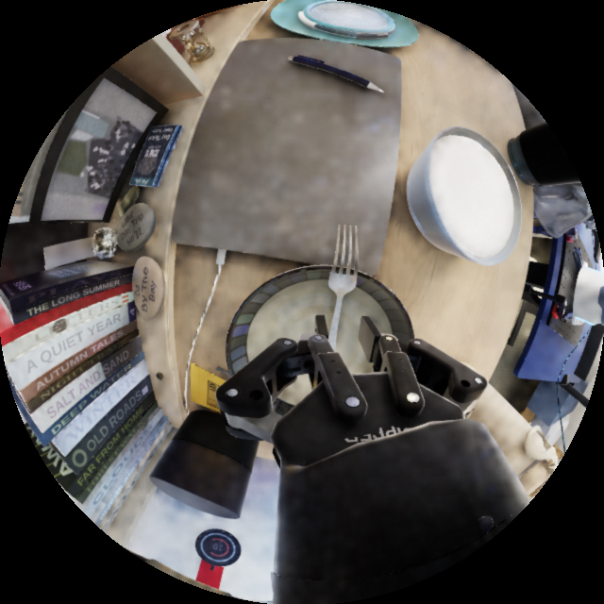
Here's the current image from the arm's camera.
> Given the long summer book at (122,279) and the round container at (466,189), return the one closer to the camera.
The round container is closer.
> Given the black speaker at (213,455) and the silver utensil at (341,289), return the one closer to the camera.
The silver utensil is closer.
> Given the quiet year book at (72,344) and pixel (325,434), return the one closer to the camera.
Pixel (325,434) is closer.
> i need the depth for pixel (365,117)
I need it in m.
The depth is 0.170 metres.
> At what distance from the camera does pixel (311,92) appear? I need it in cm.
About 16.3 centimetres from the camera.
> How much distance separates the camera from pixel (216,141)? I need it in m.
Approximately 0.184 metres.
